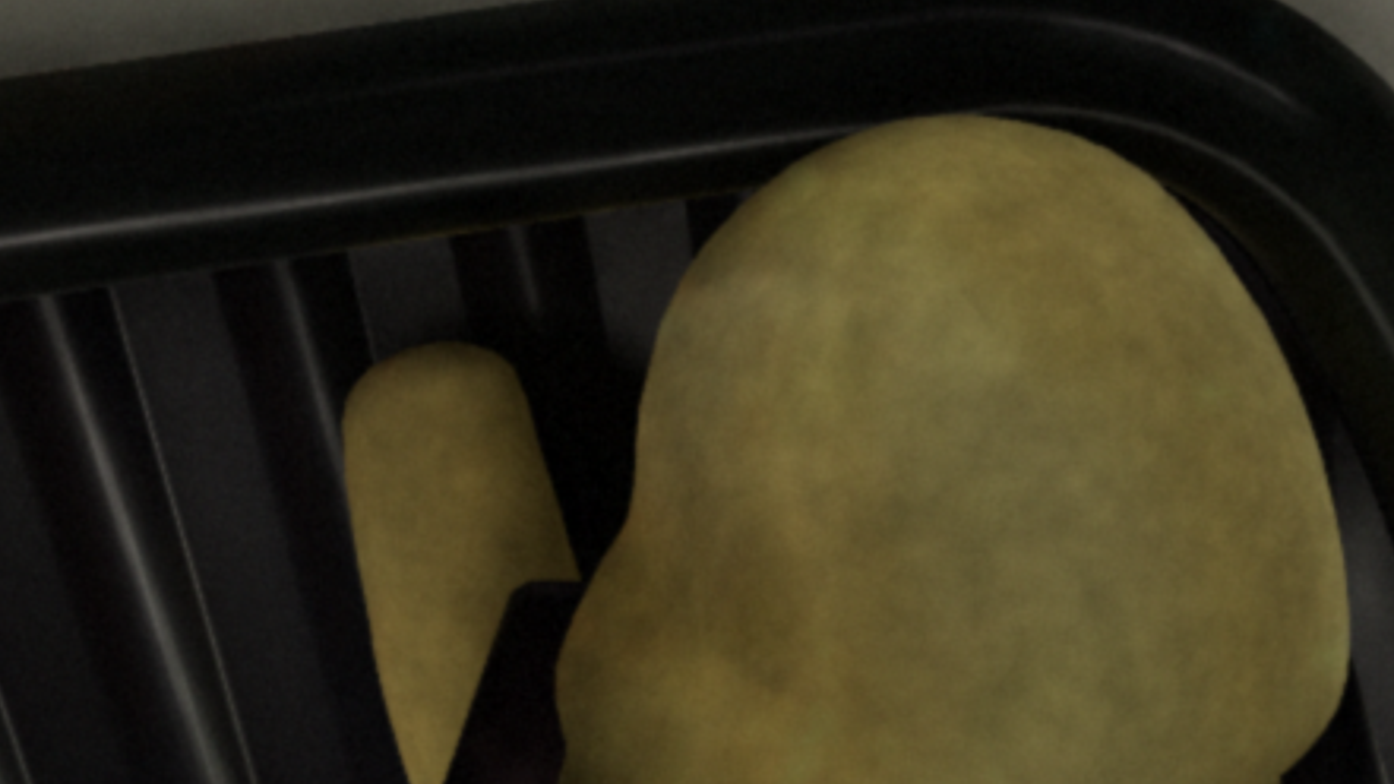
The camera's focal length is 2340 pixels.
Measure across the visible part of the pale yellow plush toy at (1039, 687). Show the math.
Physical size ≈ 4.7 cm
Edges: (559, 657), (1336, 707)
Apparent size = sqrt((1336 - 559)^2 + (707 - 657)^2) = 779 px
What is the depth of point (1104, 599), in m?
0.13
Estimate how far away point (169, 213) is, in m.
0.14
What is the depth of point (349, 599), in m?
0.18
